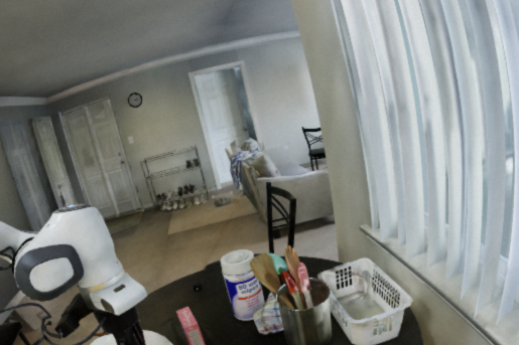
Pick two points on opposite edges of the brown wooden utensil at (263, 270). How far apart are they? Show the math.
Physical size ~ 10.8 cm
Endpoints: (259, 255), (271, 292)
Size in pixels = sqrt((271 - 259)**2 + (292 - 255)**2) = 39 px
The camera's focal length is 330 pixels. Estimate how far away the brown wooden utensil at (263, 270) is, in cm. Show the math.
Distance = focal length * physical size / size in pixels = 330 * 10.8 / 39 = 91.4 cm
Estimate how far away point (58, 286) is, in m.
0.462
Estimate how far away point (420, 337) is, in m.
0.725
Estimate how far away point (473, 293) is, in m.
0.634
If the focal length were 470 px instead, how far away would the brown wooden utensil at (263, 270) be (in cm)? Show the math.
Distance = focal length * physical size / size in pixels = 470 * 10.8 / 39 = 130.2 cm
